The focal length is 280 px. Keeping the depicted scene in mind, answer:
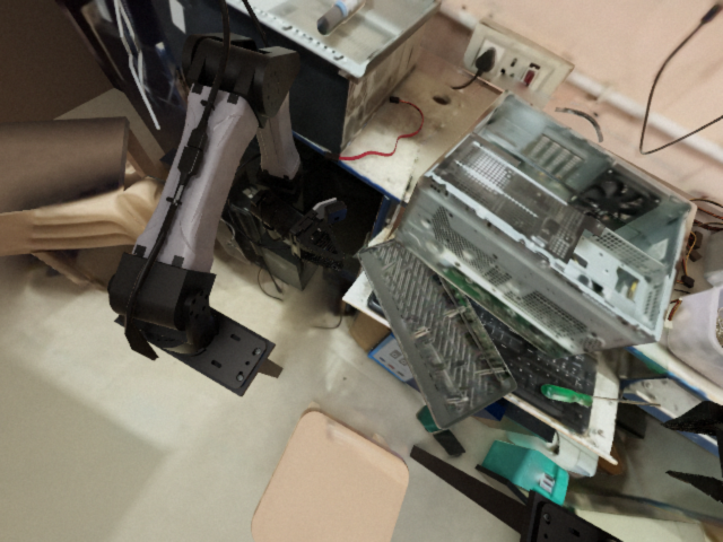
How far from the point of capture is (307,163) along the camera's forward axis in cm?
65.9

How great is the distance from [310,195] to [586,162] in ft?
1.901

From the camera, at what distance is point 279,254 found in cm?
104.4

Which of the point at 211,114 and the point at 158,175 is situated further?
the point at 158,175

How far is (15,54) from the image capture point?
4.053ft

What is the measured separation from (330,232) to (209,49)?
29.5 centimetres

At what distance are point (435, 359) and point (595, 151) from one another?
16.56 inches

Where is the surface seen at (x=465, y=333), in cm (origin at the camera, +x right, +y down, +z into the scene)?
(19.3, 11.6, 52.5)

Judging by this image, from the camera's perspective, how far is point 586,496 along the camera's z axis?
3.455 feet

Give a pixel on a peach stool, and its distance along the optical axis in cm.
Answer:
(316, 500), 62.8 cm

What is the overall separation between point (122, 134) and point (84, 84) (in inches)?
45.95

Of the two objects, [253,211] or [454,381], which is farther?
[253,211]

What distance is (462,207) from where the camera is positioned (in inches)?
14.22

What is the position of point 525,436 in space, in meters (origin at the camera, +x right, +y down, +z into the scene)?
(0.602, 0.606, 1.038)

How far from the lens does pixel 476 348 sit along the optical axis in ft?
1.695

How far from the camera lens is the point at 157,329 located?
0.325 metres

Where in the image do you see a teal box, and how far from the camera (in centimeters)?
(545, 477), 88.9 centimeters

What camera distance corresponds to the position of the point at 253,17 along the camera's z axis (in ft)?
1.214

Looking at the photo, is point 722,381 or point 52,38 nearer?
point 722,381
